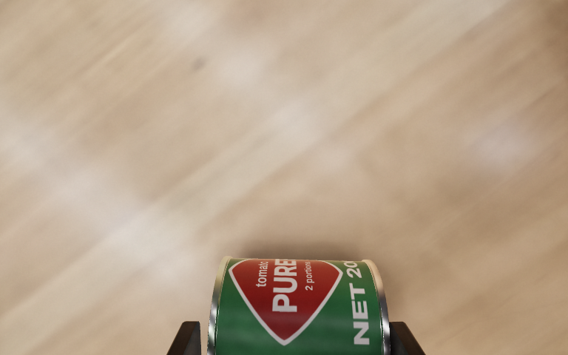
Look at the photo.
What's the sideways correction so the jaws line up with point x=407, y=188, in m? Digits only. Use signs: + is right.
0.067
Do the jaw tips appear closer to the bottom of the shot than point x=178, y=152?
yes
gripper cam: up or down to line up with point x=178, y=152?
up
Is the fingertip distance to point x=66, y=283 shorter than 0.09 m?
no
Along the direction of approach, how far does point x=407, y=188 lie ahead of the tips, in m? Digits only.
0.046
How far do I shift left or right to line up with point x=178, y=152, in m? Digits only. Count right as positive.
-0.064
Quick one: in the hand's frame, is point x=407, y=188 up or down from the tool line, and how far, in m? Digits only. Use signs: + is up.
0.055
